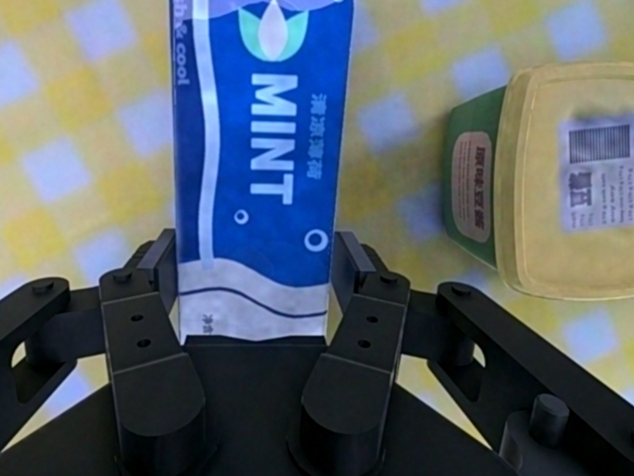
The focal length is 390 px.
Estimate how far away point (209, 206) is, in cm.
13.2
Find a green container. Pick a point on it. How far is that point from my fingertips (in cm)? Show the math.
Where the fingertips would meet: pixel (258, 255), depth: about 15.4 cm
Green container: pixel (610, 187), depth: about 14.7 cm
Ahead = object depth - fingertip depth = 14.7 - 15.4 = -0.7 cm
Right of the fingertips: about 13.2 cm
Down from the fingertips: about -2.7 cm
Distance = sqrt(ahead^2 + right^2 + down^2) = sqrt((-0.7)^2 + 13.2^2 + (-2.7)^2) = 13.5 cm
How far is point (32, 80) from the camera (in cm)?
19.7
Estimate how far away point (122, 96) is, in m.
0.20
